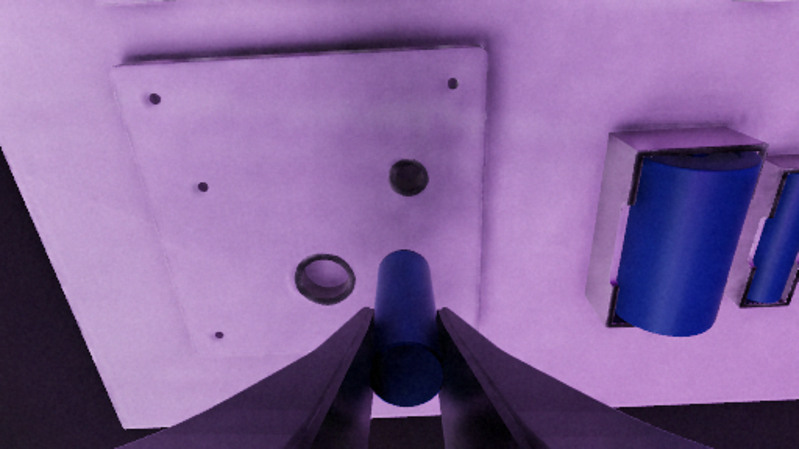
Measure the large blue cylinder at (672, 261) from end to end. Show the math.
Real size ≈ 5.9 cm
Opposite edges: (652, 333), (705, 153)
Size in pixels = √((705 - 652)² + (333 - 153)²) = 188 px
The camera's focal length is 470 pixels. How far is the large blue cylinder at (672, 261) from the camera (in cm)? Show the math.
Distance from the camera = focal length · real size / size in pixels = 470 · 5.9 / 188 = 14.8 cm
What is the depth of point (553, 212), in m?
0.171
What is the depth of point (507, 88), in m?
0.151
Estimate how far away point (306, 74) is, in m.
0.140
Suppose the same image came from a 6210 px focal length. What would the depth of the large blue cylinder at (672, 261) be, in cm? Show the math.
Distance from the camera = focal length · real size / size in pixels = 6210 · 5.9 / 188 = 194.9 cm
